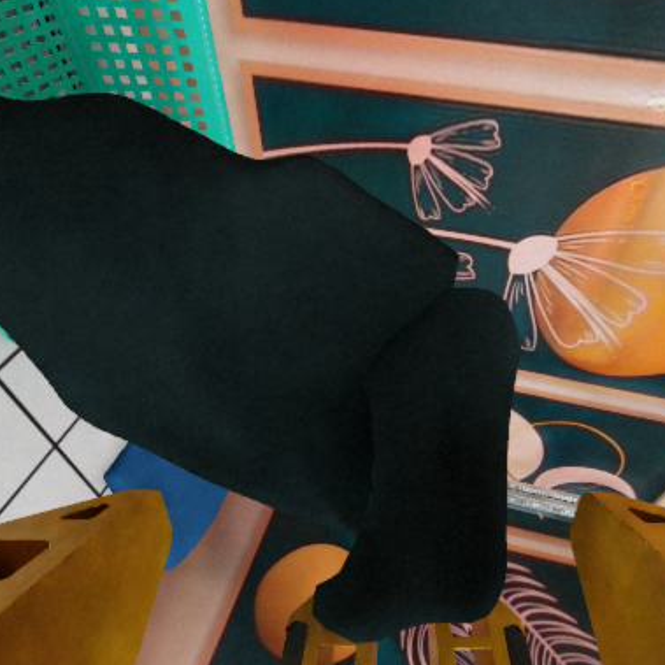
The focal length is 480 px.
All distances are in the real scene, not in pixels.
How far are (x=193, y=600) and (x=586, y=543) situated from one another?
0.750m

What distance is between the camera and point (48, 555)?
0.214 ft

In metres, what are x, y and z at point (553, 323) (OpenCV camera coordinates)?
(0.269, -0.007, 0.555)

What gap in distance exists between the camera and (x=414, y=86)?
45.4 centimetres

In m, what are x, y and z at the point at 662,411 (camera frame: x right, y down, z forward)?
(0.442, 0.107, 0.582)

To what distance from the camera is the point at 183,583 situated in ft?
2.319

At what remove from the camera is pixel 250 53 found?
48.7cm

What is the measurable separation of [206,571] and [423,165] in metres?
0.648

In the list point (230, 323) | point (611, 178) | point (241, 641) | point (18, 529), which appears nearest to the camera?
point (18, 529)

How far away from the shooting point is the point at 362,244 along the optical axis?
0.112 metres

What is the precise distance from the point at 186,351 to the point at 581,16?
41.2 centimetres

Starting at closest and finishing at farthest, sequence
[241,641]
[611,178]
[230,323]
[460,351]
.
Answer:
[460,351] → [230,323] → [611,178] → [241,641]

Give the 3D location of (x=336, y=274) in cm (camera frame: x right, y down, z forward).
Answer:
(0.2, -1.2, 11.3)

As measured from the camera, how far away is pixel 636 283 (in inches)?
19.31

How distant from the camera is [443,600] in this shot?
0.080 m

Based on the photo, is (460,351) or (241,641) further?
(241,641)

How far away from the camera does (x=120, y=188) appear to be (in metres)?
0.121

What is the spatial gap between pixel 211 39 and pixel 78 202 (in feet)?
1.180

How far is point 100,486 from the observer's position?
0.537 meters

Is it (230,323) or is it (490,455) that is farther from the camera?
(230,323)

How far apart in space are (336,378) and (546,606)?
2.420 ft

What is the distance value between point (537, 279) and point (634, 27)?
0.753 feet

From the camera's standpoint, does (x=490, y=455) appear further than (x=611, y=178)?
No
